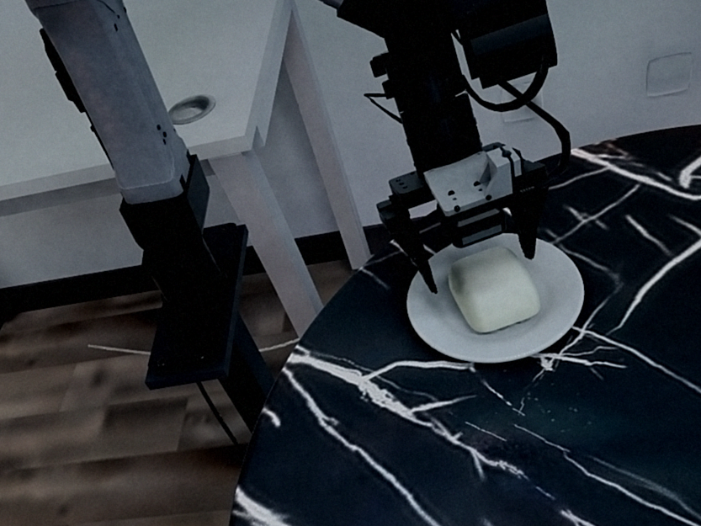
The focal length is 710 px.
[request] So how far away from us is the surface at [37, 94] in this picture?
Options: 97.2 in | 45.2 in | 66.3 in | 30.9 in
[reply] 45.2 in
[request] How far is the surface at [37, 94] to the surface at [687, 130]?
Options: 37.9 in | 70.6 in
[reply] 37.9 in
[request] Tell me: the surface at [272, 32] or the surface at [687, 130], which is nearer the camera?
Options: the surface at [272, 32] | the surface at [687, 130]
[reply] the surface at [687, 130]
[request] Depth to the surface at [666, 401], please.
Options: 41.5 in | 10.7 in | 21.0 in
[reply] 21.0 in
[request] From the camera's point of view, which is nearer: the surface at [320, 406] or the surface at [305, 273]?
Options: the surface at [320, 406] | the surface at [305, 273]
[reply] the surface at [320, 406]
